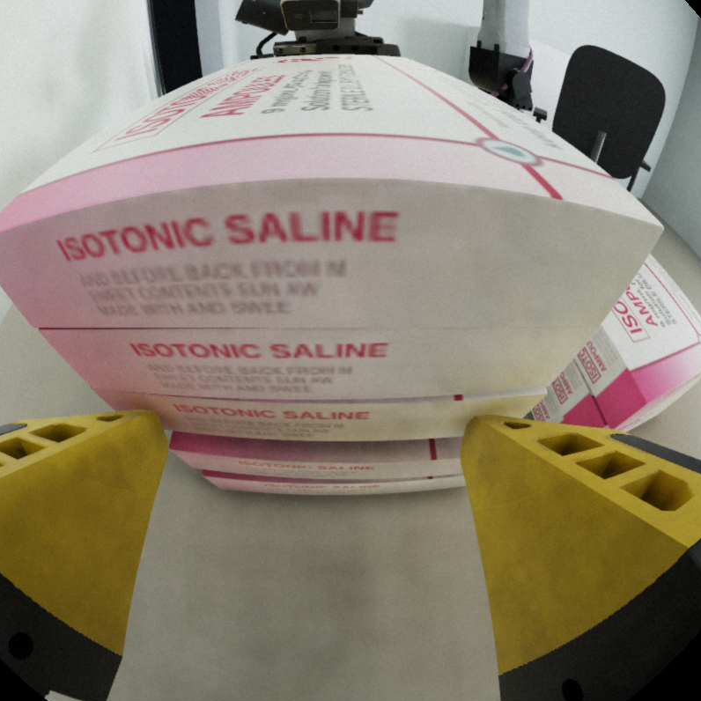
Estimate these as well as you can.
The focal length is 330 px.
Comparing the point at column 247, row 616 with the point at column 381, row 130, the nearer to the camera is the point at column 381, row 130.
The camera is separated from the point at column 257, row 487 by 0.123 m.
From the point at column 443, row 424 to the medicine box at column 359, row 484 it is 0.055 m.
